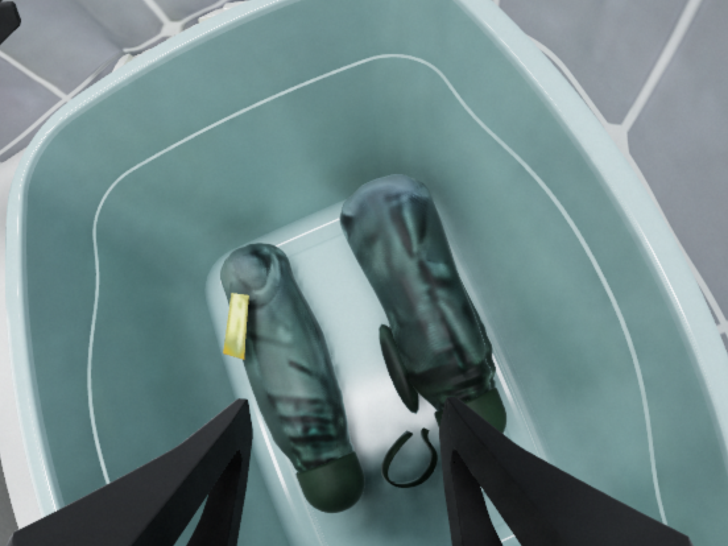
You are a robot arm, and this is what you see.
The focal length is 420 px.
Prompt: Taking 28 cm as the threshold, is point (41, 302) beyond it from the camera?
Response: No.

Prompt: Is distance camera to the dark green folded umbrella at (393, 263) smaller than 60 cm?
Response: Yes.

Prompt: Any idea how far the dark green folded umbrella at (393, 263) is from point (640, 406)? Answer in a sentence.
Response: The dark green folded umbrella at (393, 263) and point (640, 406) sit about 15.3 cm from each other.

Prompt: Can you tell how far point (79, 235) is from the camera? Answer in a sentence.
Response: Point (79, 235) is at a depth of 17.1 cm.

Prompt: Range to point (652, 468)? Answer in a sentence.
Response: From the lens, point (652, 468) is about 11.9 cm away.

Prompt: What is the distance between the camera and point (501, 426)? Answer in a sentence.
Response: Measured from the camera, point (501, 426) is 21.6 cm away.

